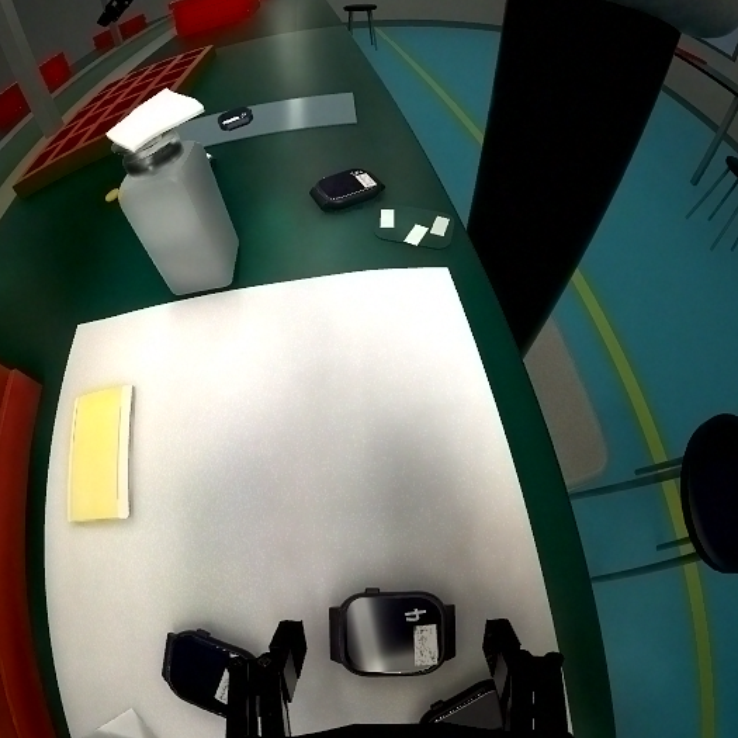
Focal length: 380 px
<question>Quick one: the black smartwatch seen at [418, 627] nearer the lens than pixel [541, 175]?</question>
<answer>Yes</answer>
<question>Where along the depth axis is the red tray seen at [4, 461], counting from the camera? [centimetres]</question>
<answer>The red tray seen at [4, 461] sits 16.3 centimetres from the camera.</answer>
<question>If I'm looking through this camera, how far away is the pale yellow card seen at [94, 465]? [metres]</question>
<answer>From the lens, the pale yellow card seen at [94, 465] is about 0.181 metres away.</answer>
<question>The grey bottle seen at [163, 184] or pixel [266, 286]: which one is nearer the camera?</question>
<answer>Between pixel [266, 286] and the grey bottle seen at [163, 184], the nearer to the camera turns out to be the grey bottle seen at [163, 184].</answer>
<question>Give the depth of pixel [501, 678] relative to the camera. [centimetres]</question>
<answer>Measured from the camera, pixel [501, 678] is 9.2 centimetres away.</answer>
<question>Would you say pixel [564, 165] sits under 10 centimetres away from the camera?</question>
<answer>No</answer>
